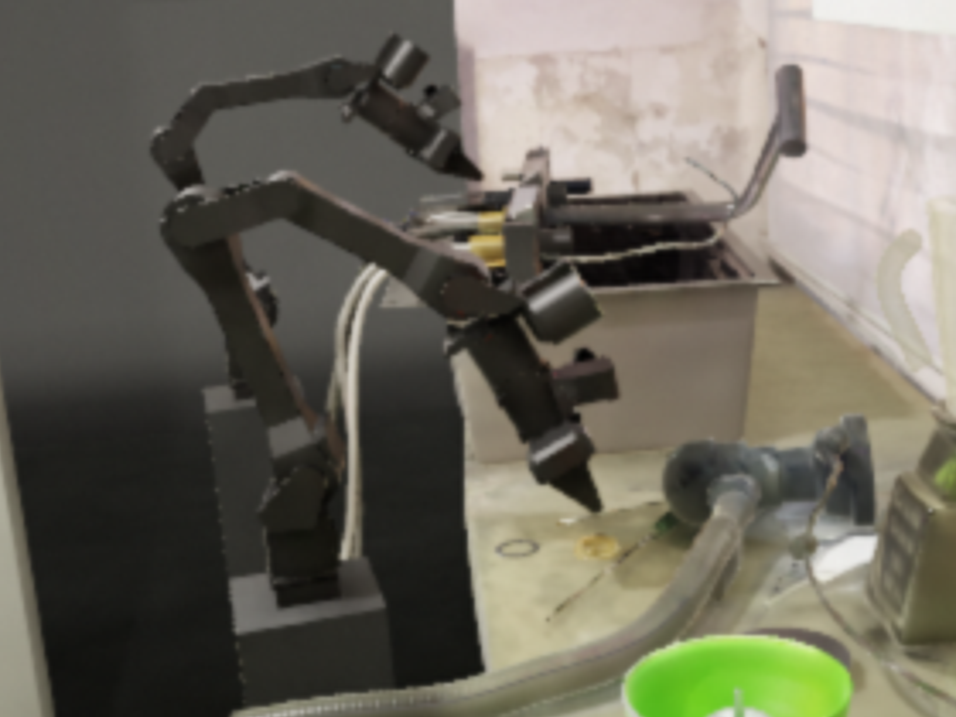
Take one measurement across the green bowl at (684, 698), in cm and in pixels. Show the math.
True span ≈ 14.5 cm
Edges: (629, 715), (846, 715)
Span in pixels = 846 - 629 = 217 px
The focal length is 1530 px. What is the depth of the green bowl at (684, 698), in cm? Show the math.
Distance = focal length * true span / span in pixels = 1530 * 14.5 / 217 = 102.2 cm
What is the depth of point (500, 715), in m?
1.205
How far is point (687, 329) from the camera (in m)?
1.779
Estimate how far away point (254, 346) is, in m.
1.428
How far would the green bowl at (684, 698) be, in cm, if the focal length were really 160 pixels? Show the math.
Distance = focal length * true span / span in pixels = 160 * 14.5 / 217 = 10.7 cm
